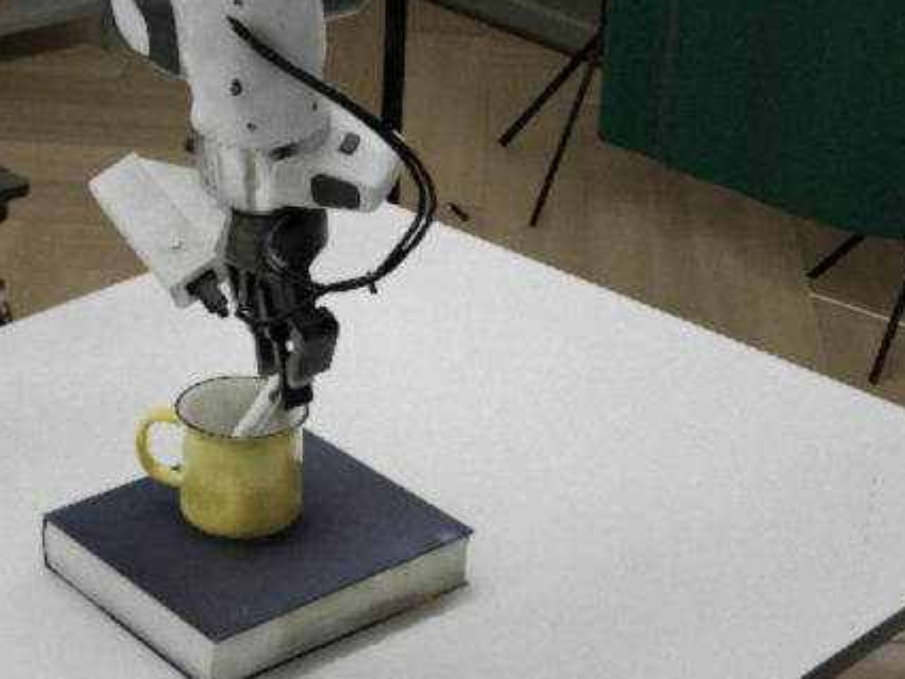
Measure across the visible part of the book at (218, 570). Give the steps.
True size ≈ 24.9 cm
Edges: (104, 613), (419, 497)
Size in pixels = √((419 − 104)² + (613 − 497)²) = 336 px
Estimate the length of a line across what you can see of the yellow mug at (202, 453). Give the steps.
True size ≈ 12.3 cm
Edges: (136, 447), (301, 462)
Size in pixels = √((301 − 136)² + (462 − 447)²) = 166 px
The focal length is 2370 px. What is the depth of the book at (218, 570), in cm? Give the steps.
Distance = focal length × true size / size in pixels = 2370 × 24.9 / 336 = 175.6 cm
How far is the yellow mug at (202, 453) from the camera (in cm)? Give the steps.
Distance = focal length × true size / size in pixels = 2370 × 12.3 / 166 = 175.6 cm
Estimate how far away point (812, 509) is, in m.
1.831
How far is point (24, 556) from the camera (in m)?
1.741
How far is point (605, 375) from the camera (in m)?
2.032
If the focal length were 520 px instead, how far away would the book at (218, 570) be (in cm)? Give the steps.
Distance = focal length × true size / size in pixels = 520 × 24.9 / 336 = 38.5 cm
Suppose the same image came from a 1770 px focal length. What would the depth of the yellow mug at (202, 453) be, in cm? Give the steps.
Distance = focal length × true size / size in pixels = 1770 × 12.3 / 166 = 131.2 cm
